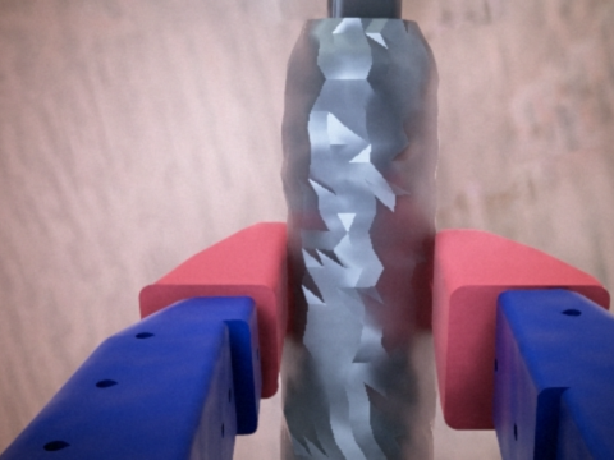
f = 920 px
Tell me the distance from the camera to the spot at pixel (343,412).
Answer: 10.2 centimeters
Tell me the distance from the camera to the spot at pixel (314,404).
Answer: 10.2 centimeters
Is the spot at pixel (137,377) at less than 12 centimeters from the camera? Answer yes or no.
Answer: Yes
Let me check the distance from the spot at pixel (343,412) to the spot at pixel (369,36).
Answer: 4.1 centimeters
